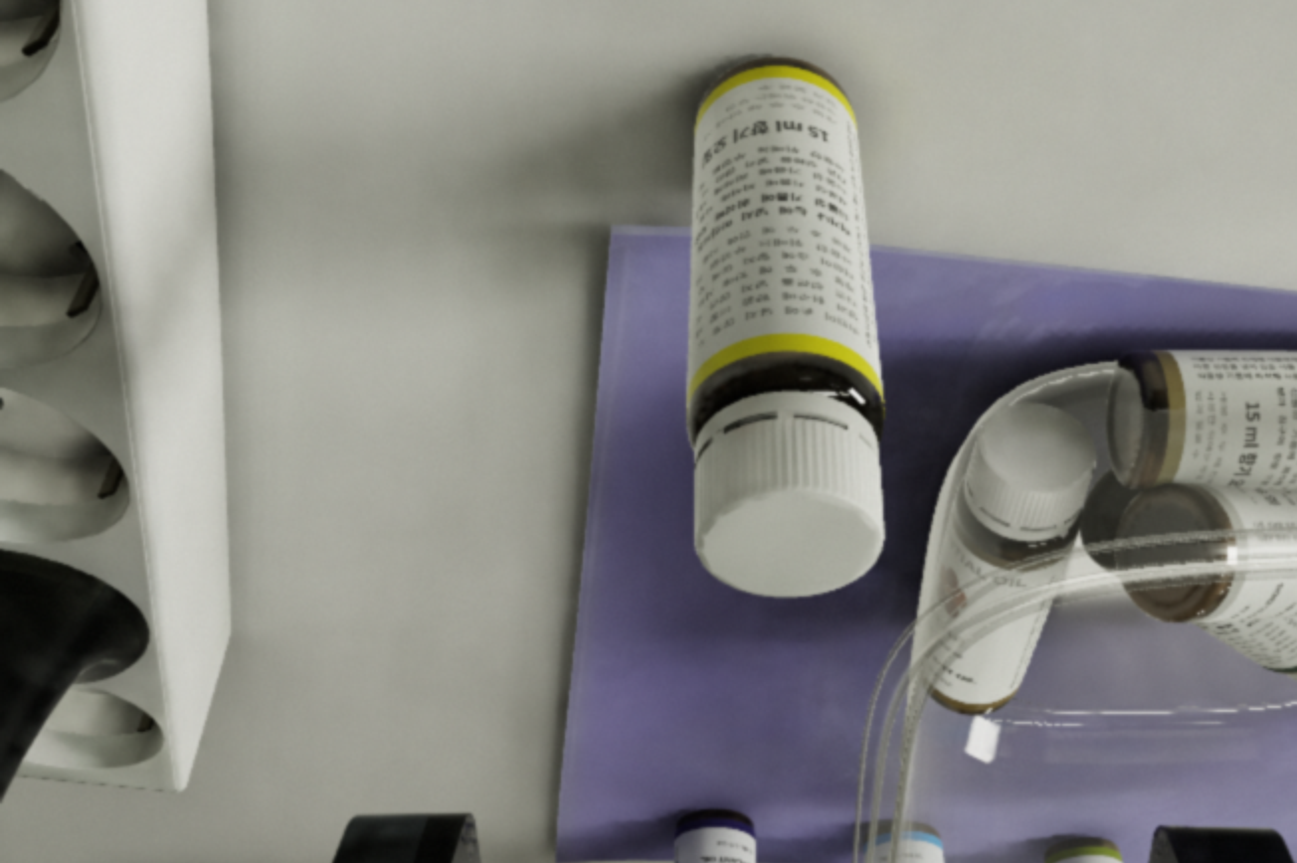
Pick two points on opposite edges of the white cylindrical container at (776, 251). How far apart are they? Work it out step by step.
True span ≈ 2.3 cm
Edges: (690, 252), (868, 251)
Span in pixels = √((868 − 690)² + (252 − 251)²) = 178 px
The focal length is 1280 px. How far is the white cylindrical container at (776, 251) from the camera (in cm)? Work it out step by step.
Depth = focal length × true span ÷ span in pixels = 1280 × 2.3 ÷ 178 = 16.5 cm
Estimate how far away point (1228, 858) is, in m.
0.076
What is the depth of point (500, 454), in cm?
25.1
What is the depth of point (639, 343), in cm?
22.2
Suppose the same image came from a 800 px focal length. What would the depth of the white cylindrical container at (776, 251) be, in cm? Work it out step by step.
Depth = focal length × true span ÷ span in pixels = 800 × 2.3 ÷ 178 = 10.3 cm
